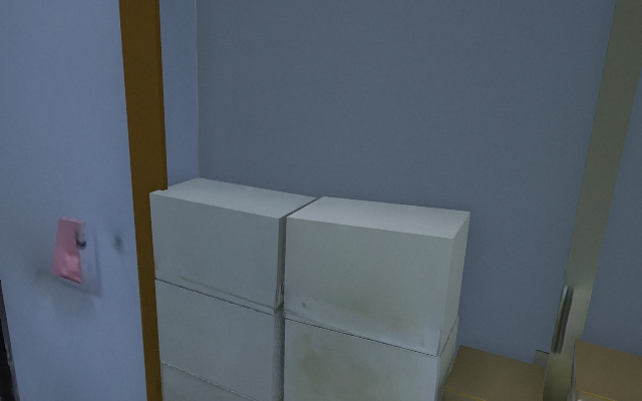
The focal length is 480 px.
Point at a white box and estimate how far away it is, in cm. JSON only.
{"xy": [388, 279], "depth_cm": 73.6}
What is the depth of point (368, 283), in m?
0.754
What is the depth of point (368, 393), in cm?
81.0
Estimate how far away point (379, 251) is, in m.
0.731
